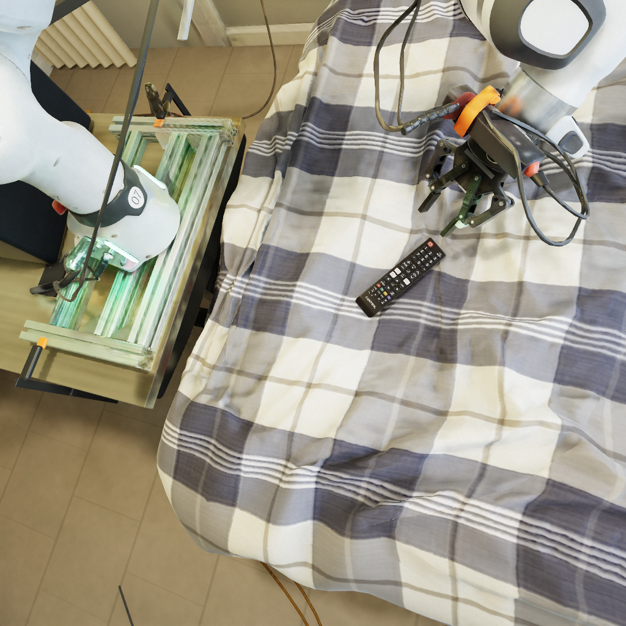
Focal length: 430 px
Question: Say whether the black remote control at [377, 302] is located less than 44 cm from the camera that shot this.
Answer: no

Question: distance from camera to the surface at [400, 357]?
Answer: 71.6 cm

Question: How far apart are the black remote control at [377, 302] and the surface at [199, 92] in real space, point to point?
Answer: 170.8 cm

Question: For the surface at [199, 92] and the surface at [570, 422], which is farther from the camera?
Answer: the surface at [199, 92]

